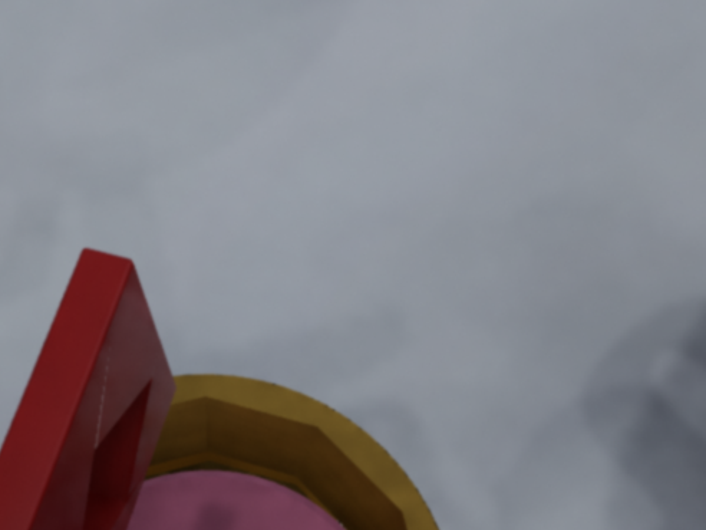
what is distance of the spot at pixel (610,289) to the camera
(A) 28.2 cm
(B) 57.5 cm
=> A
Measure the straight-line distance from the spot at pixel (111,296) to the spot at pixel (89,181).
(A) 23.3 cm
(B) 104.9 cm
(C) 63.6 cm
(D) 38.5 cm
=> A
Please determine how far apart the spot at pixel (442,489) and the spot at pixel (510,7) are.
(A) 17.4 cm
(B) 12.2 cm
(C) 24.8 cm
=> B
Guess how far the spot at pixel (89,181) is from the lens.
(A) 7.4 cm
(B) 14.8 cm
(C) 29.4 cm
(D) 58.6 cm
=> C
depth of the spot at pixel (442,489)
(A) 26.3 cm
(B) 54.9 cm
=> A
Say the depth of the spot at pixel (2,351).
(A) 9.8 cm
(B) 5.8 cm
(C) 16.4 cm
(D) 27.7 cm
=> D
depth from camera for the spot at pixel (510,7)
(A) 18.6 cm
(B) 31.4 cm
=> B
